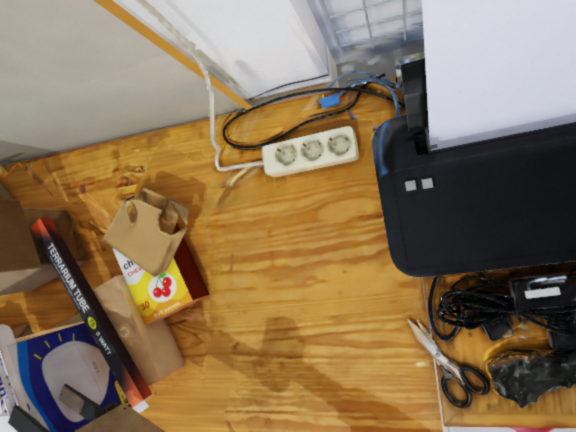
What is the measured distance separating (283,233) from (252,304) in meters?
0.142

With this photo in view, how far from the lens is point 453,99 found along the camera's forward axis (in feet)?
1.741

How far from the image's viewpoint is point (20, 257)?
70.5 centimetres

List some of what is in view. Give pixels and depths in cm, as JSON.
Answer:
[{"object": "cream power strip", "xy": [307, 153], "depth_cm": 73.4}, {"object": "slim dark tube box", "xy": [93, 312], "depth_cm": 73.2}]

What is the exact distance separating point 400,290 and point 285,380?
255mm

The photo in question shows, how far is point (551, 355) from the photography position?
2.040ft

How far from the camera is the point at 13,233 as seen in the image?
0.713 metres

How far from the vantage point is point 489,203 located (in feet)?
1.862

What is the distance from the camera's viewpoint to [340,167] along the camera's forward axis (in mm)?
740

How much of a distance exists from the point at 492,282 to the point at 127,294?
599 millimetres

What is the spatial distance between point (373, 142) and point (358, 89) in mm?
152

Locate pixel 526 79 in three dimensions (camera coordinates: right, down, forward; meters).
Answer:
(0.267, -0.154, 0.506)

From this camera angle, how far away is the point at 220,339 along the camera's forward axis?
0.792 meters

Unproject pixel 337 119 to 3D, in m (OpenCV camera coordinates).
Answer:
(0.083, -0.165, 0.744)

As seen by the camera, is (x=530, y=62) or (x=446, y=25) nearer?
(x=446, y=25)

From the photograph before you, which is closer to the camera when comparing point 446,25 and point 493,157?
point 446,25

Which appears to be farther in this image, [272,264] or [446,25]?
[272,264]

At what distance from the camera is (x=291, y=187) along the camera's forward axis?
76.3cm
